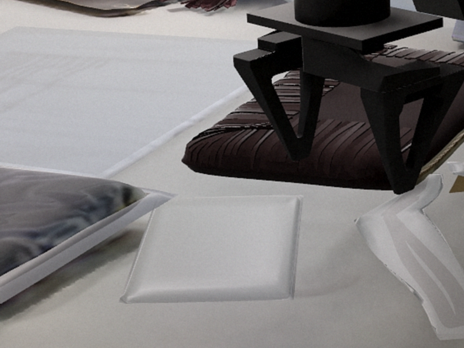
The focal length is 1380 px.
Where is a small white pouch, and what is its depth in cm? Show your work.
Location: (239, 267)
Opposite edges: (137, 250), (298, 247)
Apparent size = √((298 - 137)² + (250 - 247)²) = 161 px
True size ≈ 9.9 cm
Distance = focal length · true size / apparent size = 1380 · 9.9 / 161 = 84.9 cm
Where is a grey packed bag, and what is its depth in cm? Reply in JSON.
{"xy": [48, 240], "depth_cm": 83.0}
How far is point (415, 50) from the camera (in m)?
1.144
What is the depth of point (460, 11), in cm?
85.7
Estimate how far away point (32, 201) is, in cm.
86.6
